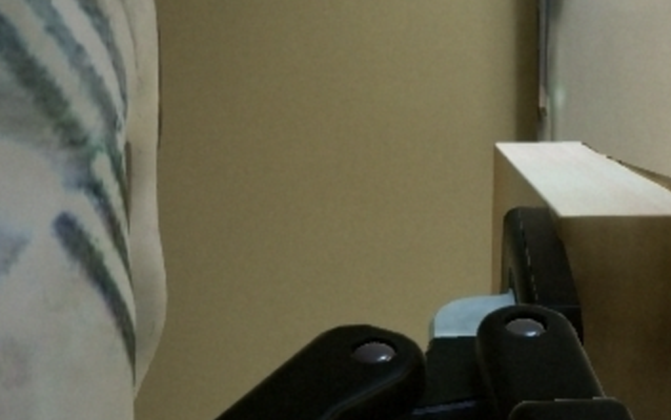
between point (361, 35) and point (147, 174) which is further from camera
Answer in a sentence.
Point (361, 35) is more distant.
I'm trying to figure out if point (365, 317) or point (58, 390) is closer to the camera. Which? Tell me briefly.
Should be point (58, 390).
Is point (101, 294) at a shallower depth than point (281, 321)? Return a boolean.
true
